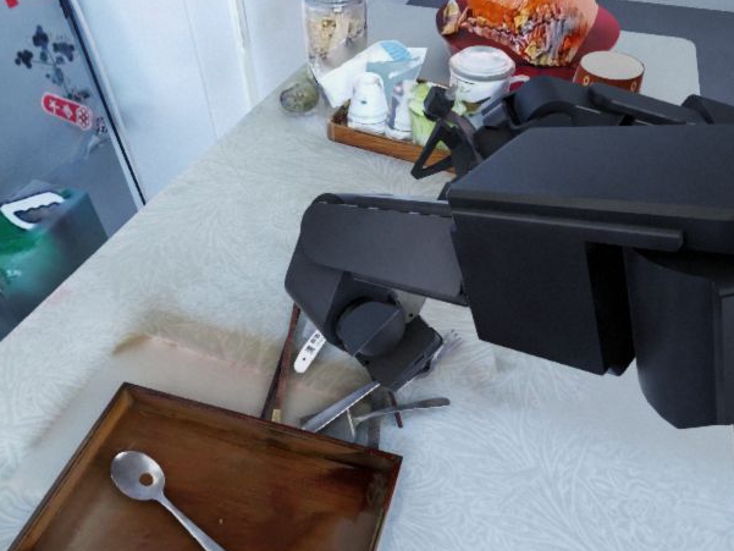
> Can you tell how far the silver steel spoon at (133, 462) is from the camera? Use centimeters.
54.4
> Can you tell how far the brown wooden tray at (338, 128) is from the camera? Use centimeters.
90.2
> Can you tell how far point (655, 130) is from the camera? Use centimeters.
27.6
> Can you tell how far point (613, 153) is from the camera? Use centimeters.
26.9
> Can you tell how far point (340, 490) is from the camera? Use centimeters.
52.5
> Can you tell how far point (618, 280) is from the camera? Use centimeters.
27.3
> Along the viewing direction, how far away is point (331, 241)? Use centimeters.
40.5
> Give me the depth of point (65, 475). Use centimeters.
51.3
